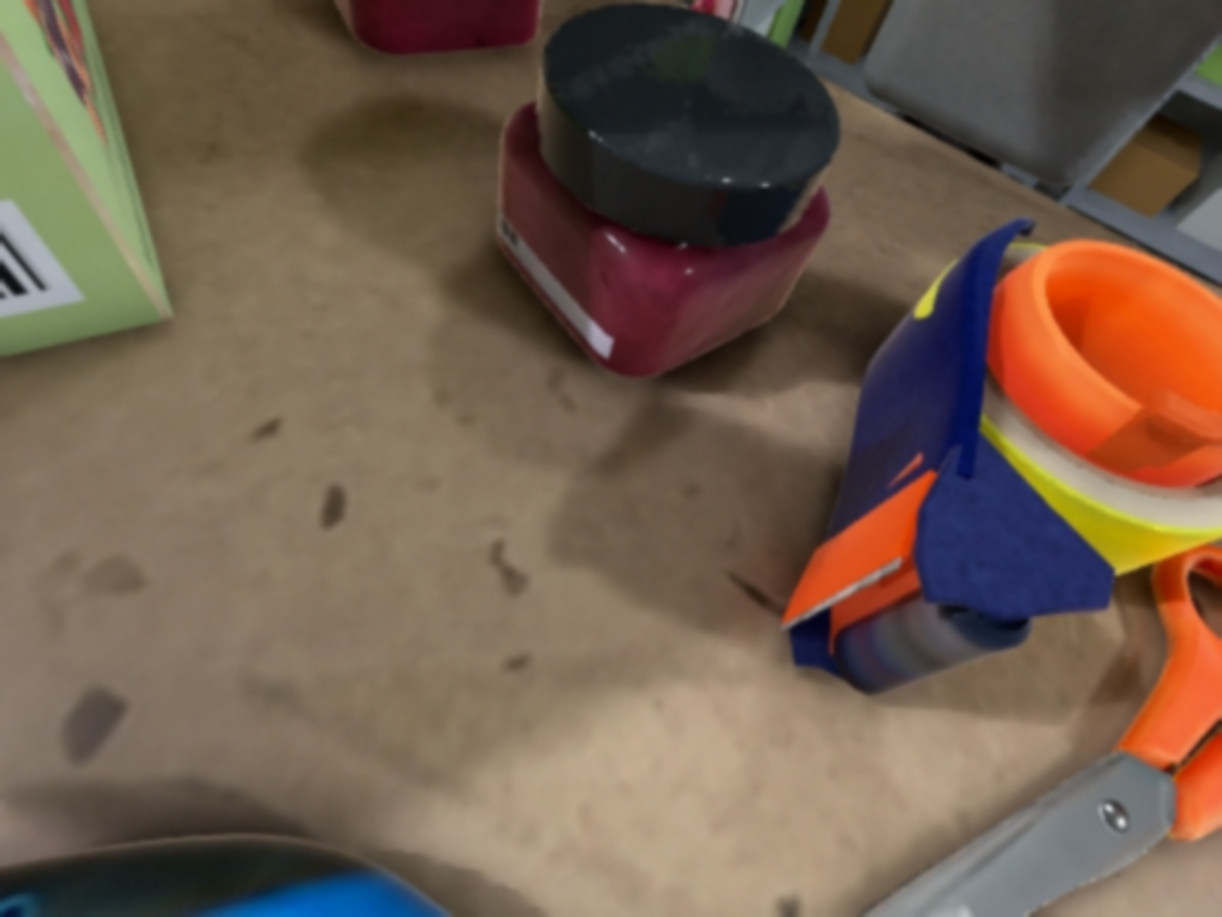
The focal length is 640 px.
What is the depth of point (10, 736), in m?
0.132
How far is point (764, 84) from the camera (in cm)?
18.2
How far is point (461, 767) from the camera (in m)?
0.144
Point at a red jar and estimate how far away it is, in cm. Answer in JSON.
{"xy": [647, 285], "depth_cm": 17.2}
